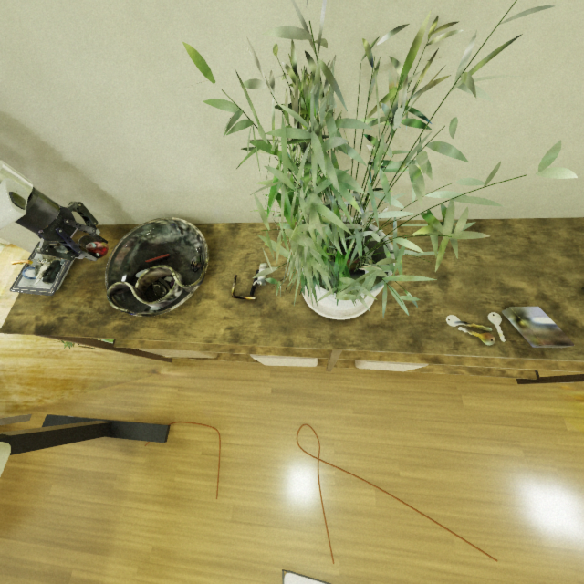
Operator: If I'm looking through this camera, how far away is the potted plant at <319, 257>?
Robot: 24 centimetres
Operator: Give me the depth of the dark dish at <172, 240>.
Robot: 69 centimetres
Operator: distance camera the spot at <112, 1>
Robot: 31 centimetres
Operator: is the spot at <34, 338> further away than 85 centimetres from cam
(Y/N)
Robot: Y
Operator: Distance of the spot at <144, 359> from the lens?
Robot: 136 centimetres
